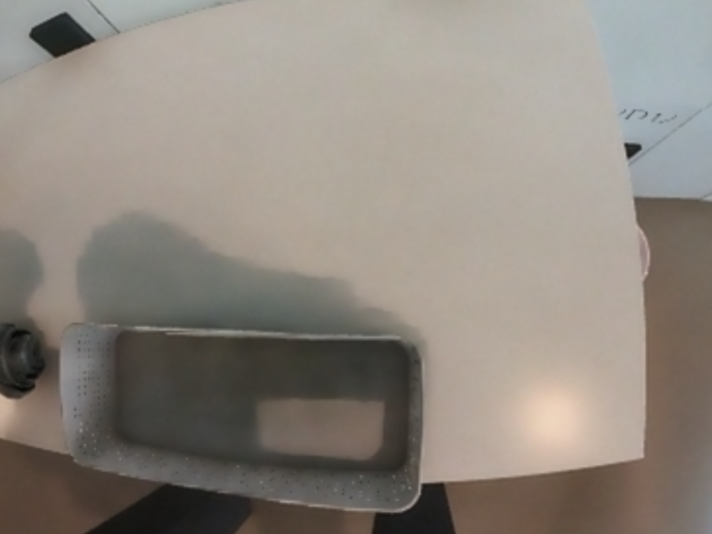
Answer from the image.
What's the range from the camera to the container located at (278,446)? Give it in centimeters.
28

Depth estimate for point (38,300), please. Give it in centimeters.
32

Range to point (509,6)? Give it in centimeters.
31

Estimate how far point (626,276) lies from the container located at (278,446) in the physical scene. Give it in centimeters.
28

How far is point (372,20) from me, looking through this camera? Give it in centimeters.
32

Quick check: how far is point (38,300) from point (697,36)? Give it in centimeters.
73

